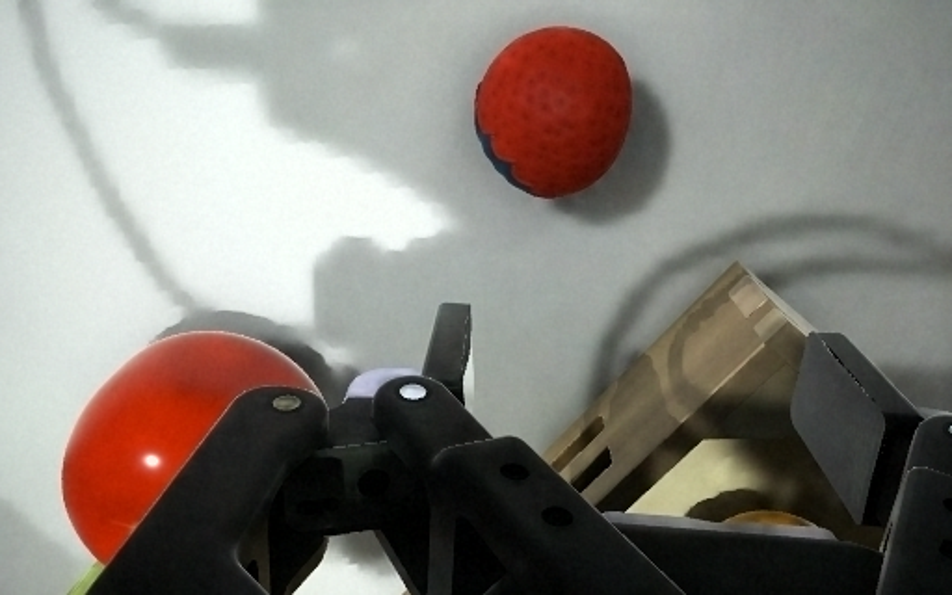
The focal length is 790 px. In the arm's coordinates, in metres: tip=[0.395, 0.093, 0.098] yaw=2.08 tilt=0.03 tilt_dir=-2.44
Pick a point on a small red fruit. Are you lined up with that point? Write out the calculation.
Small red fruit: at (575, 75)
Going straight down, the gripper lands at: (592, 232)
Error right in the picture ≈ -0.014 m
Error up in the picture ≈ 0.051 m
Picture right, in the arm's axes = (cos(yaw), sin(yaw)) = (cos(2.08), sin(2.08)) = (-0.487, 0.873)
Picture up, in the arm's axes = (-sin(yaw), cos(yaw)) = (-0.873, -0.487)
Move = error right × picture right + error up × picture up = -0.014 × (-0.487, 0.873) + 0.051 × (-0.873, -0.487) = (-0.038, -0.037) m
Goal = tip + move = (0.395, 0.093) + (-0.038, -0.037) = (0.357, 0.056) m
Length of the move = √((-0.038)² + (-0.037)²) = 0.053 m
Lined up (within 0.02 m)? 0.053 ≥ 0.02, so no
